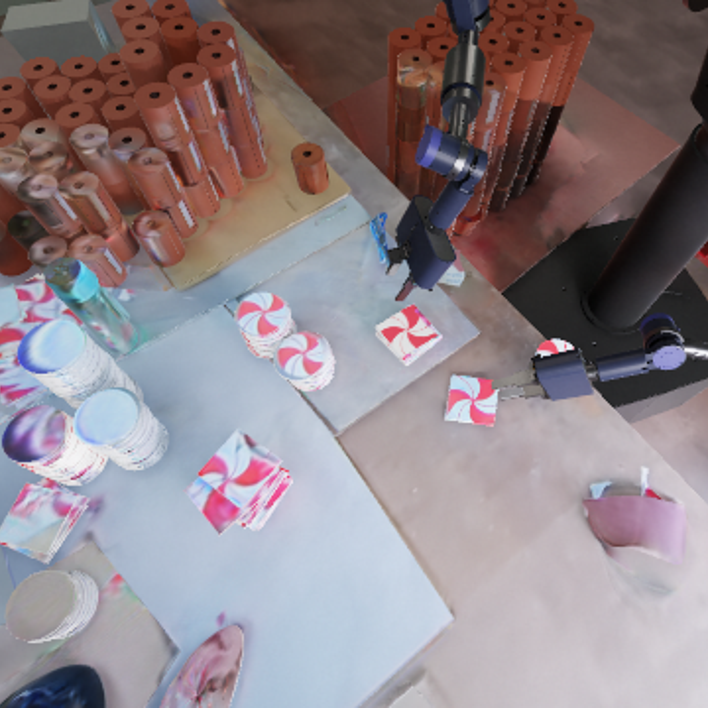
Give me the depth of the pink curved band near [614, 526]. Measure in inches. Just the number. -> 37.4
Give me the width of the pink curved band near [614, 526], please. Measure in inches. Just the number. -> 4.1
Which of these is closer to the viewer: the brown cardboard sheet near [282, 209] or the swirl square near [482, 400]? -> swirl square
